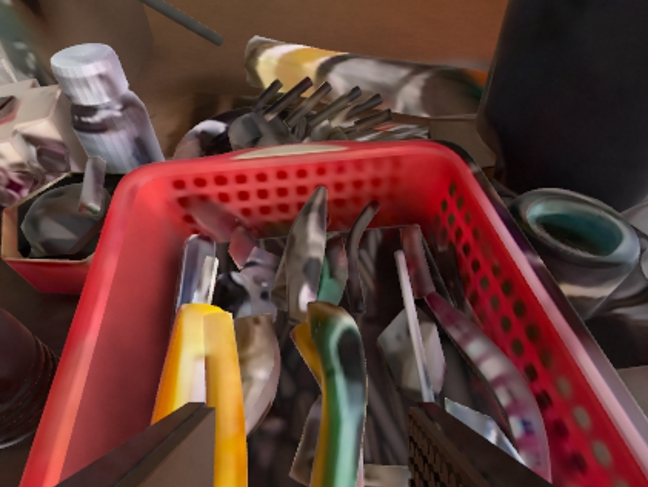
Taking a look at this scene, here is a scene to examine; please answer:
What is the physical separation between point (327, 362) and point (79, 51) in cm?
25.4

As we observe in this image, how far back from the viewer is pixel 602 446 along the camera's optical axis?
0.475 ft

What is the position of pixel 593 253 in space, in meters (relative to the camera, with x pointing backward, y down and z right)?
(-0.237, 0.006, 0.162)

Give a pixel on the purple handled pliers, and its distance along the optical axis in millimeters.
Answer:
[528,430], 163 millimeters

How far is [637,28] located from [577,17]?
0.031 metres

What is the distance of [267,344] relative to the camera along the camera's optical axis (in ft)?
0.589

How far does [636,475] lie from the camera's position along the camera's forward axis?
0.133 metres

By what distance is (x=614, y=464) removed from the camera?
0.140m

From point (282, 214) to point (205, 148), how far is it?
121mm

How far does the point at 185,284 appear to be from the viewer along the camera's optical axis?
0.689 ft

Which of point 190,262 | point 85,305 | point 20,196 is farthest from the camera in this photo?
point 20,196

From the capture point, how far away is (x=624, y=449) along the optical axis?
13.7cm

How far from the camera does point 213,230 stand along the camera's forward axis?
10.36 inches

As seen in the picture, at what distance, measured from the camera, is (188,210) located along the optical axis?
0.251 m

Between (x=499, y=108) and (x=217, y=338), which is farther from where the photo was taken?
(x=499, y=108)

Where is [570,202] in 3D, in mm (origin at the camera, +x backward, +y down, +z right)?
(-255, -27, 159)

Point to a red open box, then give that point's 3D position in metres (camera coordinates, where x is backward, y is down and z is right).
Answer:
(60,273), at (-0.232, 0.018, -0.160)

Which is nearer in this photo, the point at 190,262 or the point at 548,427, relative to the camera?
the point at 548,427

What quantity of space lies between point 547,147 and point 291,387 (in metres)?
0.244
